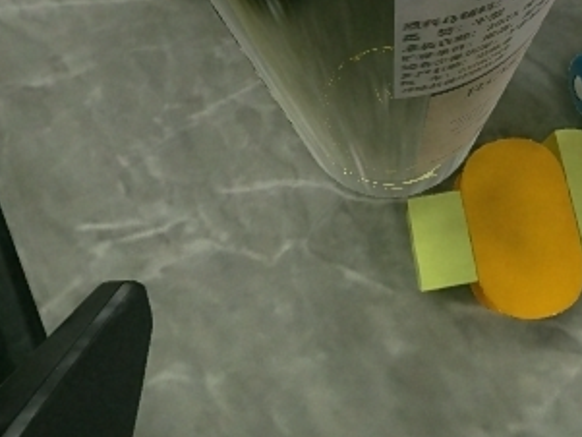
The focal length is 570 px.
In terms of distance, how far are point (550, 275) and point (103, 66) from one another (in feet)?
0.663

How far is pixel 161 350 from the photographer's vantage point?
243 millimetres

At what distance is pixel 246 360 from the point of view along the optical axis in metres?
0.236

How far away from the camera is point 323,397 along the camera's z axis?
0.752 feet

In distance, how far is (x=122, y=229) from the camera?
251 mm

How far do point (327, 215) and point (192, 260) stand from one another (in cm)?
5.5

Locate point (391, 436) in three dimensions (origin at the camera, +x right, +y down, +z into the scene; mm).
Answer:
(40, 79, 223)

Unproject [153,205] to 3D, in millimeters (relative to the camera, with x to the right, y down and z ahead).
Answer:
(-51, -8, 250)

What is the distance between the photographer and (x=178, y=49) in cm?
25.6

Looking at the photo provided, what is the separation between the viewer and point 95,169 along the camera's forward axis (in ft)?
0.841

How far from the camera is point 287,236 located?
0.783 feet

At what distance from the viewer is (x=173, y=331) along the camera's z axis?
24.3 centimetres

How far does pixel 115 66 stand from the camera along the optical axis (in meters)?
0.261

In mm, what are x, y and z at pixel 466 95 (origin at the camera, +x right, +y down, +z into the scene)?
(36, -25, 109)
